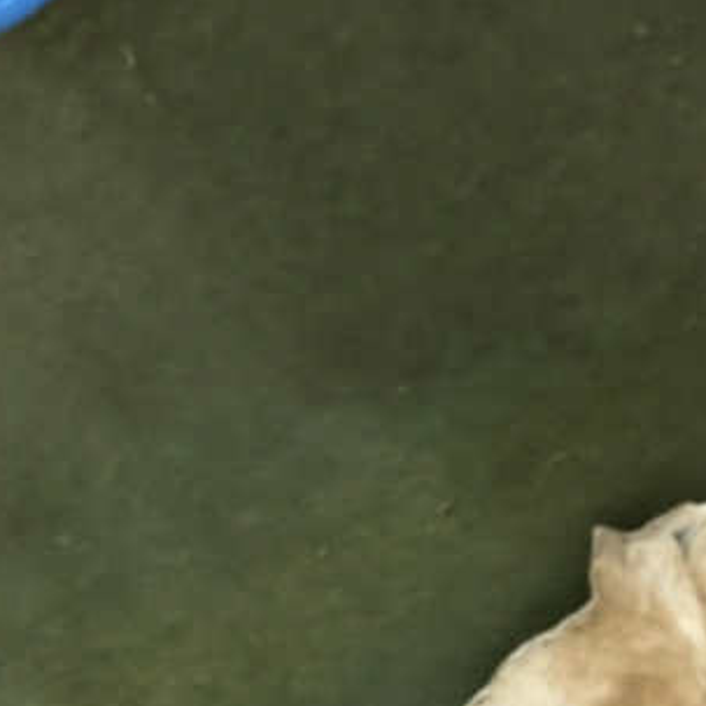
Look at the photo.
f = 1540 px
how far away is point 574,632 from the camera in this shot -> 21.3 centimetres.
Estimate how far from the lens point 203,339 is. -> It's roughly 21.1 centimetres from the lens.
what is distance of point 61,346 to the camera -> Maybe 21.2 centimetres.
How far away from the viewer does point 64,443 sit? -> It's about 21.9 centimetres away.
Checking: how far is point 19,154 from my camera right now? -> That's 20.0 centimetres.
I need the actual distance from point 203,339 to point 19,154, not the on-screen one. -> Best guess: 3.4 centimetres.
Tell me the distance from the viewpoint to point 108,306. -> It's about 21.0 centimetres away.
